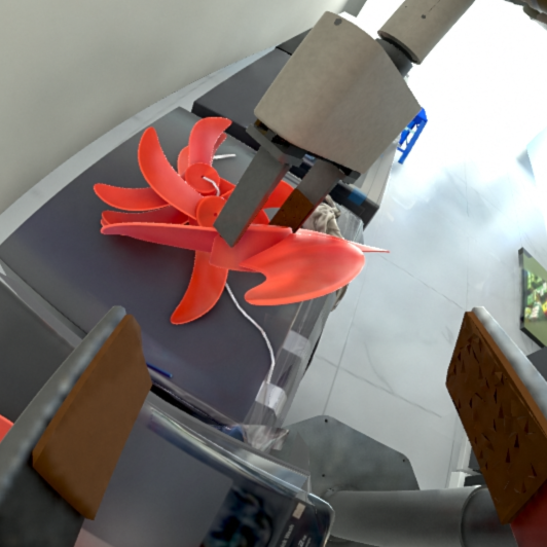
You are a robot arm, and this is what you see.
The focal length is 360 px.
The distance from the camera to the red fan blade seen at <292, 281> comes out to 6.1 in.
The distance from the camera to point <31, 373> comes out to 13.5 in.
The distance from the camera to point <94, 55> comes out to 52.5 in.
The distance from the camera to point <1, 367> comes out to 12.9 in.
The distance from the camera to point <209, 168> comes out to 24.8 in.
